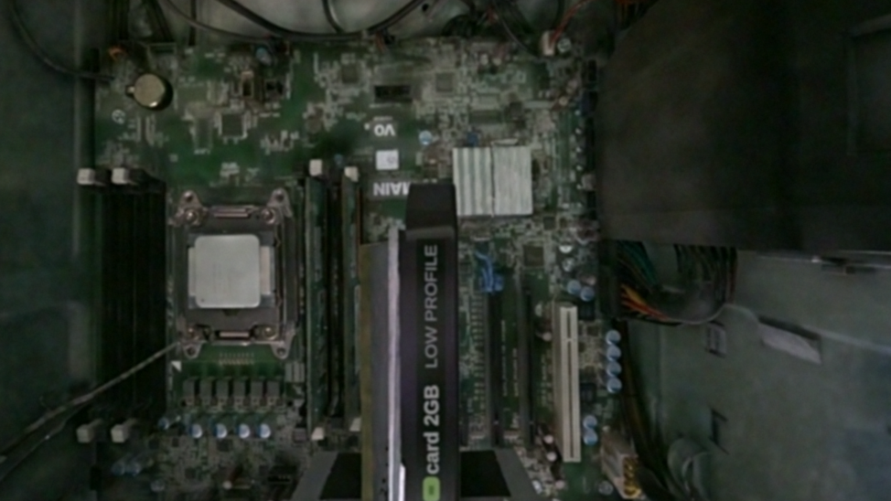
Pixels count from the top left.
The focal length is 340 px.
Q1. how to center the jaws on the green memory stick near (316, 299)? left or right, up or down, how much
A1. left by 55mm, then up by 26mm

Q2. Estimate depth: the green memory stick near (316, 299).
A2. 185mm

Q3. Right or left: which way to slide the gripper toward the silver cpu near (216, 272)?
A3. left

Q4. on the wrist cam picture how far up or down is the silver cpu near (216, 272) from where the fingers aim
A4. up by 39mm

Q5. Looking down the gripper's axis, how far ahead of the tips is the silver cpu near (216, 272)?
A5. 120mm

